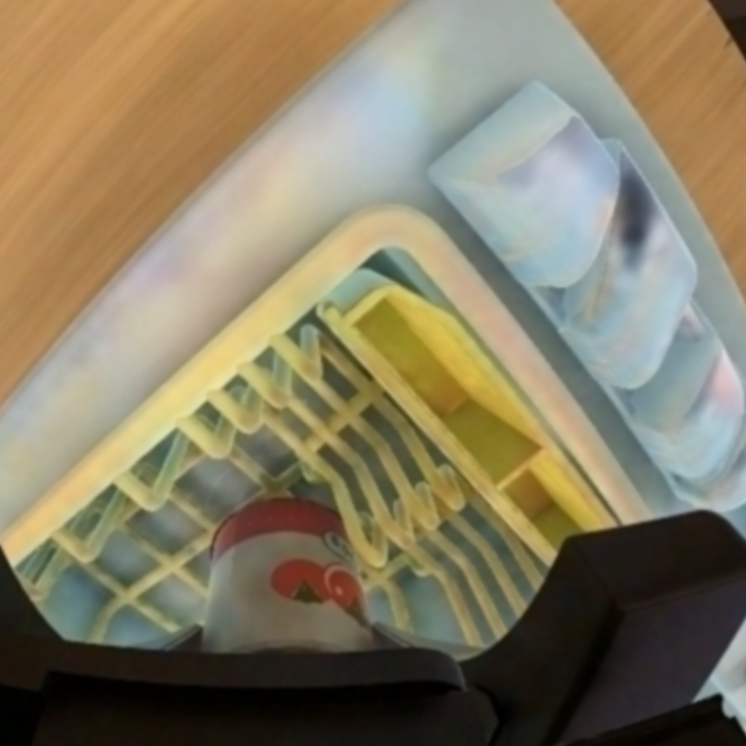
depth to the yellow dish rack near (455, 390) - 16 centimeters
the yellow dish rack side relative to gripper (left/right) - Right
